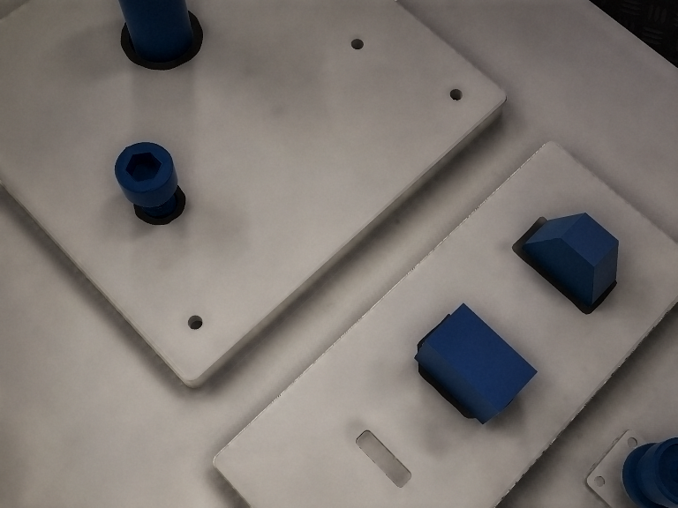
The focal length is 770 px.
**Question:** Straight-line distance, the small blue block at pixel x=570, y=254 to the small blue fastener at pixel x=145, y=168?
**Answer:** 9.9 cm

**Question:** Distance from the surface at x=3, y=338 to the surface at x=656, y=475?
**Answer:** 14.8 cm

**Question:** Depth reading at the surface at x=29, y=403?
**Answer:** 17.7 cm

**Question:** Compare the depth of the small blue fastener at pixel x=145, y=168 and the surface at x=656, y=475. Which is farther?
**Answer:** The small blue fastener at pixel x=145, y=168

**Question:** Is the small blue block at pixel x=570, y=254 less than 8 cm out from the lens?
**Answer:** Nope

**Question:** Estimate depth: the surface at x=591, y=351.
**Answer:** 17.9 cm

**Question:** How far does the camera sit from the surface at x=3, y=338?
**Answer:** 18.3 cm

